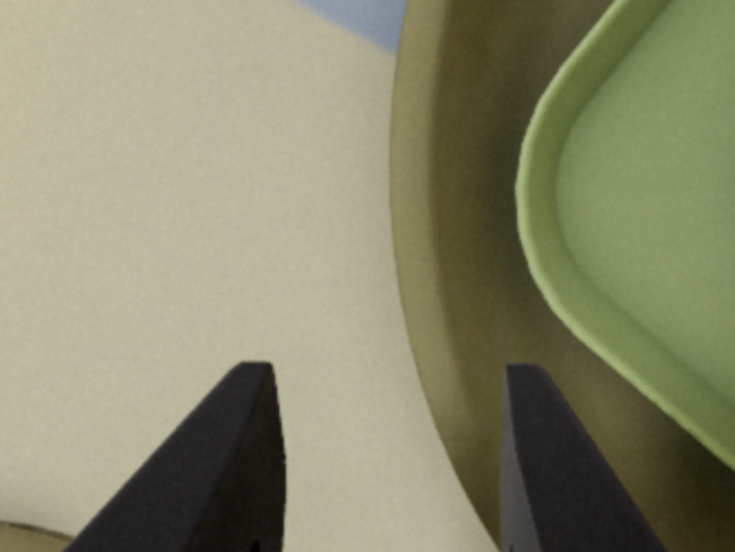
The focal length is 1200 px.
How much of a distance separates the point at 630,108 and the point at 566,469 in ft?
0.43

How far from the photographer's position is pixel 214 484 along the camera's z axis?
7.7cm

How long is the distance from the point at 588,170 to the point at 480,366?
0.04 meters

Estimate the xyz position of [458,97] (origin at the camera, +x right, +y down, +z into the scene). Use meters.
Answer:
(0.013, -0.026, 0.177)

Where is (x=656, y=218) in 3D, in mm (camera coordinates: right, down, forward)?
(49, -10, 202)

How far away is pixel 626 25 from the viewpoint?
7.44 inches

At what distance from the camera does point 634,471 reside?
20.8 centimetres

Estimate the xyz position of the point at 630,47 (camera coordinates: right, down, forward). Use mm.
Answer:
(43, -38, 196)

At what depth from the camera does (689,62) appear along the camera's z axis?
0.656ft

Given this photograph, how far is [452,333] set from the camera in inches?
6.77

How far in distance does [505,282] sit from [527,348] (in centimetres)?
1.2

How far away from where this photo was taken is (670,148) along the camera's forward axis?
0.660 feet

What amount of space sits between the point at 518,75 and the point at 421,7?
3.5 cm

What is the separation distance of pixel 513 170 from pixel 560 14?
27 millimetres

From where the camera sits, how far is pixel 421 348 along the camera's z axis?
0.17m

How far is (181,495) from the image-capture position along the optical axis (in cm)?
7.5

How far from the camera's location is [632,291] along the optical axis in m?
0.20
